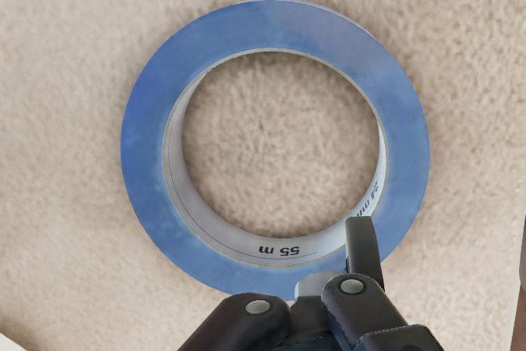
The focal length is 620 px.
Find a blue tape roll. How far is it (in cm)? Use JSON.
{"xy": [152, 118], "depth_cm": 21.0}
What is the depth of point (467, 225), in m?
0.258
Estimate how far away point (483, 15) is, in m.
0.224
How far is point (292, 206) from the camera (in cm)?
25.4
